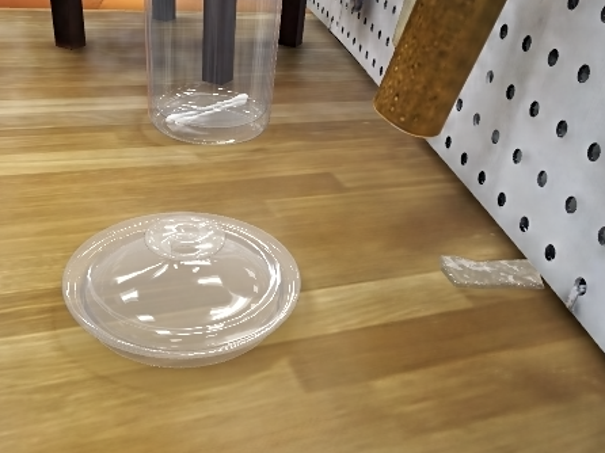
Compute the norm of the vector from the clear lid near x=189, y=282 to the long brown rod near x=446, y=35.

12.4 centimetres

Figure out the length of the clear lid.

8.9 centimetres

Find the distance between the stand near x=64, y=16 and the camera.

51.7 centimetres

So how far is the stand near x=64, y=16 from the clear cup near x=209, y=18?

25.4 centimetres

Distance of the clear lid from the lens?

21.8 centimetres

